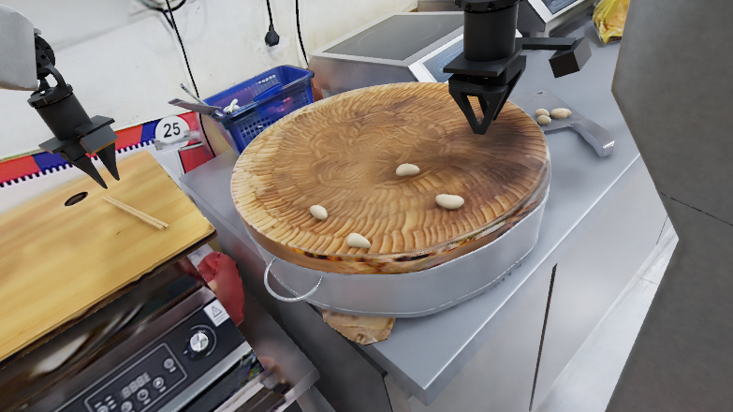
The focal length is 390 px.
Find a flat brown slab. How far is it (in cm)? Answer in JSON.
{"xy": [380, 326], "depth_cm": 50.6}
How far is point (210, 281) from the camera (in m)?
0.90
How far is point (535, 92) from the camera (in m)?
0.89
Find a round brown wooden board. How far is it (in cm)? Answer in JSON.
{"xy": [347, 143], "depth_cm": 64.7}
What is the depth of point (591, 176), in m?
0.63
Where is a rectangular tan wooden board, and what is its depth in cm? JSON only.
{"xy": [62, 259], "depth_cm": 64.5}
